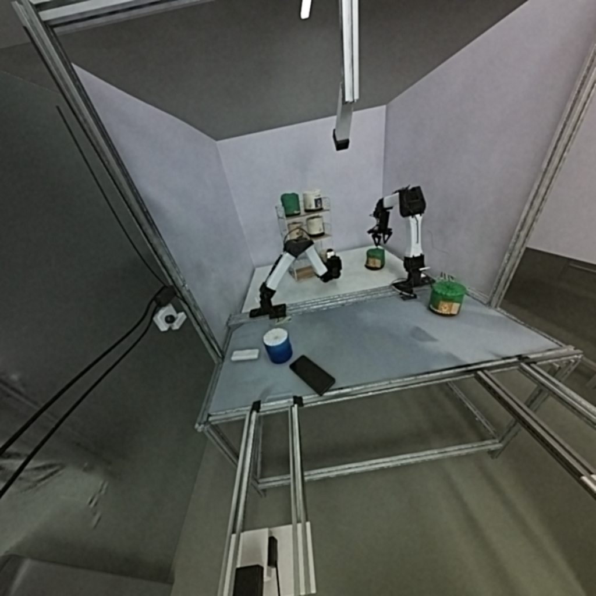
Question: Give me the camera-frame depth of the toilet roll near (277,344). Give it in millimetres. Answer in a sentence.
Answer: I'd estimate 706 mm.

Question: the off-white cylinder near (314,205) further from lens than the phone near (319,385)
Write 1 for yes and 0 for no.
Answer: 1

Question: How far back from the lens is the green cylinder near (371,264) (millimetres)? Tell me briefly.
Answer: 1283 mm from the camera.

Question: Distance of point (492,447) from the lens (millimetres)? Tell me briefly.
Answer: 903 mm from the camera.

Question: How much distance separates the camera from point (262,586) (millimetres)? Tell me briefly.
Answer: Somewhere near 286 mm.

